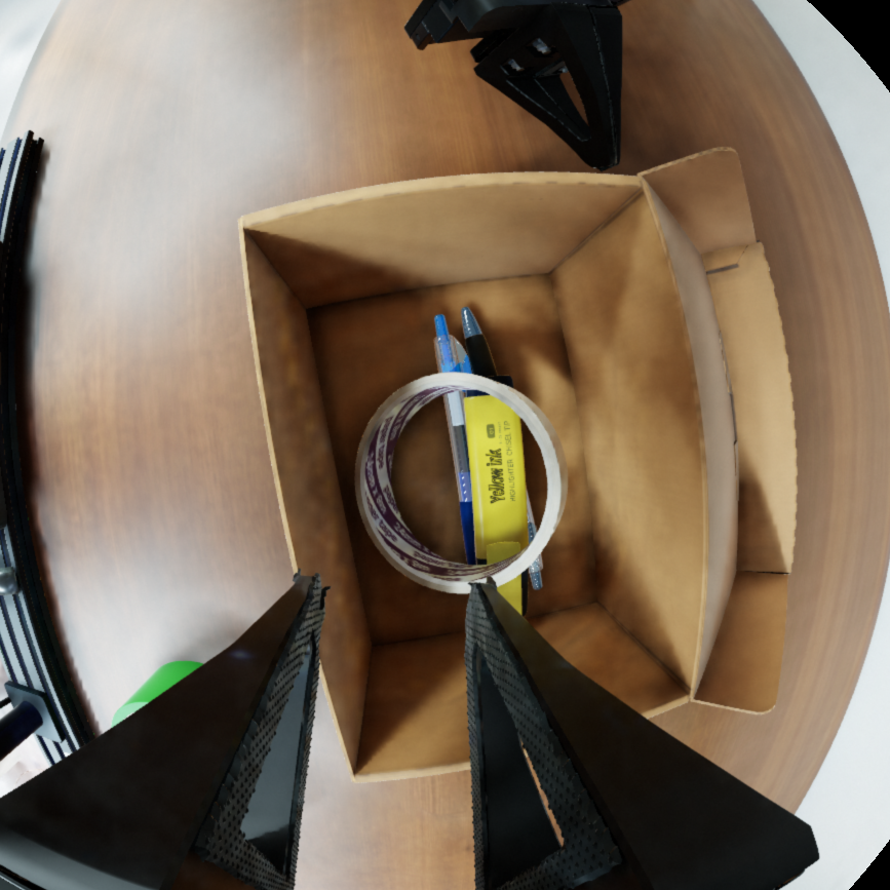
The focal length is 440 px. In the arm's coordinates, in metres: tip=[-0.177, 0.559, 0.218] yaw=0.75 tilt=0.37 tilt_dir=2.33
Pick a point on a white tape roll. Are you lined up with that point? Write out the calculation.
White tape roll: pixel (388, 532)
Going straight down, the gripper lands at: (398, 503)
Offset right in the picture ≈ -0.004 m
Offset up in the picture ≈ -0.009 m
Picture right, in the arm's axes = (cos(yaw), sin(yaw)) = (cos(0.75), sin(0.75)) = (0.732, 0.682)
Picture up, in the arm's axes = (-sin(yaw), cos(yaw)) = (-0.682, 0.732)
Move = offset right · picture right + offset up · picture up = -0.004 · (0.732, 0.682) + (-0.009) · (-0.682, 0.732) = (0.003, -0.009) m
Target = tip + move = (-0.177, 0.559) + (0.003, -0.009) = (-0.174, 0.550) m
Distance to move = √(0.003² + (-0.009)²) = 0.009 m
Lined up (within 0.02 m)? 0.009 < 0.02, so yes
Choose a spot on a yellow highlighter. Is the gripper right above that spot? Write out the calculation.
Yellow highlighter: pixel (491, 462)
Going straight down, the gripper lands at: (398, 503)
Offset right in the picture ≈ 0.040 m
Offset up in the picture ≈ 0.025 m
Picture right, in the arm's axes = (cos(yaw), sin(yaw)) = (cos(0.75), sin(0.75)) = (0.732, 0.682)
Picture up, in the arm's axes = (-sin(yaw), cos(yaw)) = (-0.682, 0.732)
Move = offset right · picture right + offset up · picture up = 0.040 · (0.732, 0.682) + 0.025 · (-0.682, 0.732) = (0.012, 0.046) m
Target = tip + move = (-0.177, 0.559) + (0.012, 0.046) = (-0.165, 0.605) m
Distance to move = √(0.012² + 0.046²) = 0.048 m
Lined up (within 0.02 m)? 0.048 ≥ 0.02, so no
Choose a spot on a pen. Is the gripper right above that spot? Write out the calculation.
Pen: pixel (482, 356)
Going straight down, the gripper lands at: (398, 503)
Offset right in the picture ≈ 0.036 m
Offset up in the picture ≈ 0.074 m
Picture right, in the arm's axes = (cos(yaw), sin(yaw)) = (cos(0.75), sin(0.75)) = (0.732, 0.682)
Picture up, in the arm's axes = (-sin(yaw), cos(yaw)) = (-0.682, 0.732)
Move = offset right · picture right + offset up · picture up = 0.036 · (0.732, 0.682) + 0.074 · (-0.682, 0.732) = (-0.024, 0.079) m
Target = tip + move = (-0.177, 0.559) + (-0.024, 0.079) = (-0.201, 0.638) m
Distance to move = √((-0.024)² + 0.079²) = 0.083 m
Lined up (within 0.02 m)? 0.083 ≥ 0.02, so no
